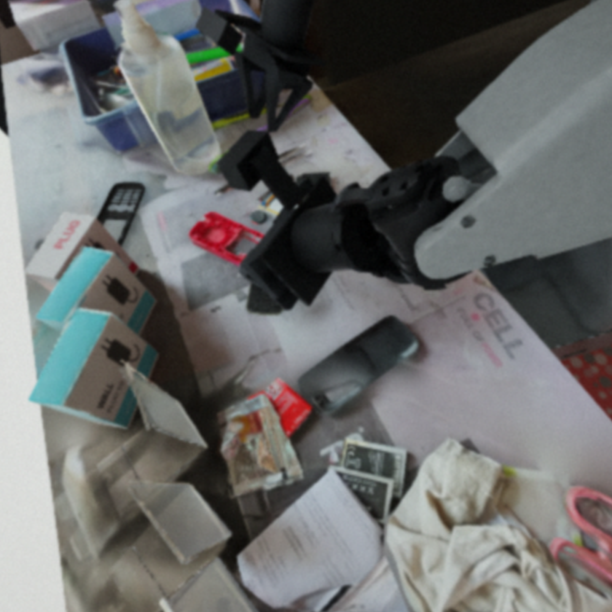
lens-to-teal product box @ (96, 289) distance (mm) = 328
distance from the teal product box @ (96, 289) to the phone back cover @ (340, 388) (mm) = 234
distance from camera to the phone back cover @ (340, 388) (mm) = 339
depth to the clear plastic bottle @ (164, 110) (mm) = 433
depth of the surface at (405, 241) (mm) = 222
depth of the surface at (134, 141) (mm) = 530
